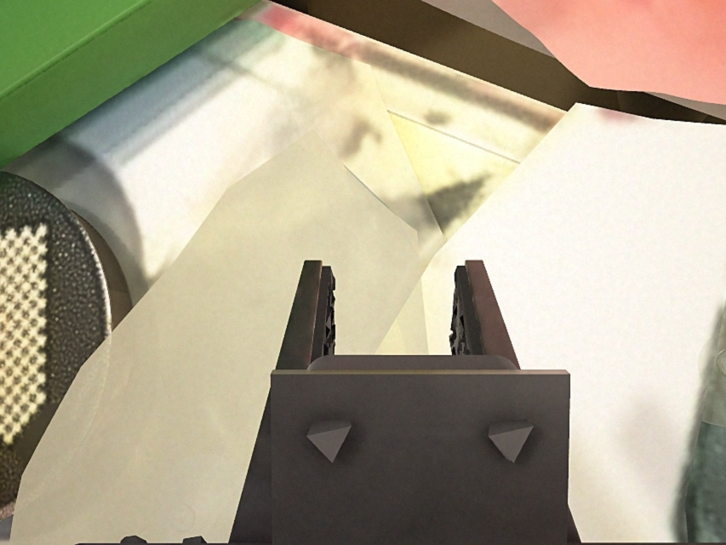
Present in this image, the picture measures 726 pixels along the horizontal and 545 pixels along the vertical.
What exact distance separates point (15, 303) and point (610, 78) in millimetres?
303

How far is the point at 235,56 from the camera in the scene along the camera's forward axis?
0.36 meters

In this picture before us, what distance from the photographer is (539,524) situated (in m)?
0.07

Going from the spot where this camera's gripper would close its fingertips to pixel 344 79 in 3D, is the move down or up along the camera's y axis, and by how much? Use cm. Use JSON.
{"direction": "up", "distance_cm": 8.8}

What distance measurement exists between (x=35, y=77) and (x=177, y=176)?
6.9 centimetres

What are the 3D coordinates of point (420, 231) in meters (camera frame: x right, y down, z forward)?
(0.023, -0.016, 0.322)

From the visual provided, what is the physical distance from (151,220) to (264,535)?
26.4 cm

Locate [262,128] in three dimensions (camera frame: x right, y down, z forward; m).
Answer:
(-0.043, -0.062, 0.349)

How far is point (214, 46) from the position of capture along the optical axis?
362mm

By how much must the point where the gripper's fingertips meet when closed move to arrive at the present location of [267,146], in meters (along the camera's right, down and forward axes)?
(-0.048, -0.061, 0.158)

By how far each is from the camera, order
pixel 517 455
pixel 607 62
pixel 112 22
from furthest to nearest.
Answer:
1. pixel 607 62
2. pixel 112 22
3. pixel 517 455

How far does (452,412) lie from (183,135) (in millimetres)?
308

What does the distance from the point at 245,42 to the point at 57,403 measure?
171mm

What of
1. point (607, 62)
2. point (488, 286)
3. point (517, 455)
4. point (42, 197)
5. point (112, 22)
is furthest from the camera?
point (607, 62)

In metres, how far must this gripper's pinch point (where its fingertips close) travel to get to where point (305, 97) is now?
0.18

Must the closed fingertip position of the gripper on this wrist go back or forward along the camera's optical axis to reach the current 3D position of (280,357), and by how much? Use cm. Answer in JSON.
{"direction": "back", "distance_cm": 3.8}

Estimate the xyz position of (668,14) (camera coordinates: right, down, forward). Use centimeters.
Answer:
(15.8, -13.3, 41.8)

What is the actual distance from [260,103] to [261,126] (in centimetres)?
1.0

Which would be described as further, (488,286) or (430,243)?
(430,243)

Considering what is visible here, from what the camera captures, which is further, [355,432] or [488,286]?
[488,286]

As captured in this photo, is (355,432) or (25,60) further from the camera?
(25,60)

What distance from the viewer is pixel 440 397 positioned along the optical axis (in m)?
0.07

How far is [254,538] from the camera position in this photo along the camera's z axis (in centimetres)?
11.3

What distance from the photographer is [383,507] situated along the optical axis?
0.244 ft

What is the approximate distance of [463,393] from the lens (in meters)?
0.07

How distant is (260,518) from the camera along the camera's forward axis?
0.382ft

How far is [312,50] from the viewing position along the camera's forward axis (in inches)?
13.68
